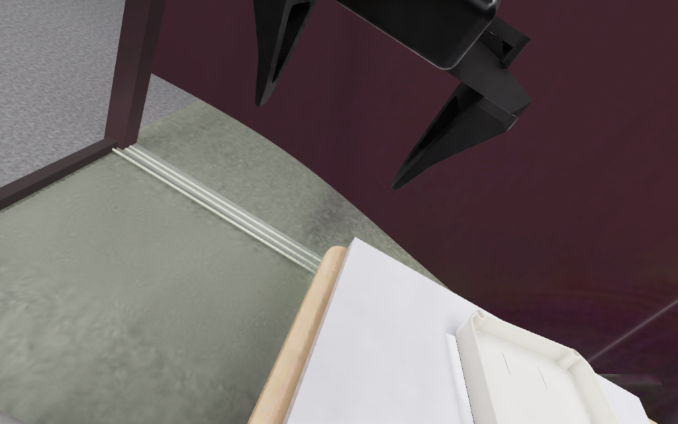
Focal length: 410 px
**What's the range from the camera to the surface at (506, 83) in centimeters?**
17.7 centimeters

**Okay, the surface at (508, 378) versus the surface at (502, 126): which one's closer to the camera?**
The surface at (502, 126)

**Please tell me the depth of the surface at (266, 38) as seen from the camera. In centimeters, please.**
19.6 centimeters

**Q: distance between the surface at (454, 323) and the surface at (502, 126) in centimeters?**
42.2 centimeters

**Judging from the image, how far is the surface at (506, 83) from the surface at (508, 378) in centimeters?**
44.1 centimeters

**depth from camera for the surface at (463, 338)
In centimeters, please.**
50.8 centimeters

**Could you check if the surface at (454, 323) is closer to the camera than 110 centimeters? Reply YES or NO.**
YES

